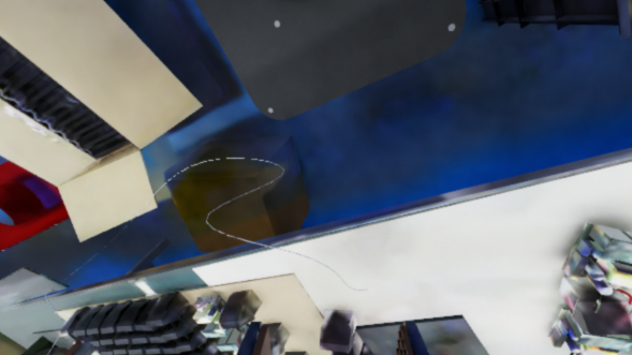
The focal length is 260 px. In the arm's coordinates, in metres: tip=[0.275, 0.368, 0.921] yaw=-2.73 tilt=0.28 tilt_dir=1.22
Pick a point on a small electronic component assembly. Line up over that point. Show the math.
Small electronic component assembly: at (603, 310)
Where the gripper would land: (386, 61)
Gap right in the image ≈ 0.219 m
Gap up in the image ≈ -0.105 m
Image right, in the arm's axes = (cos(yaw), sin(yaw)) = (cos(-2.73), sin(-2.73)) = (-0.916, -0.400)
Image up, in the arm's axes = (-sin(yaw), cos(yaw)) = (0.400, -0.916)
Move = gap right × image right + gap up × image up = 0.219 × (-0.916, -0.400) + (-0.105) × (0.400, -0.916) = (-0.243, 0.009) m
New position = tip + move = (0.275, 0.368) + (-0.243, 0.009) = (0.032, 0.377) m
Length of the move = √((-0.243)² + 0.009²) = 0.243 m
Lined up before moving (within 0.02 m)? 0.243 ≥ 0.02, so no
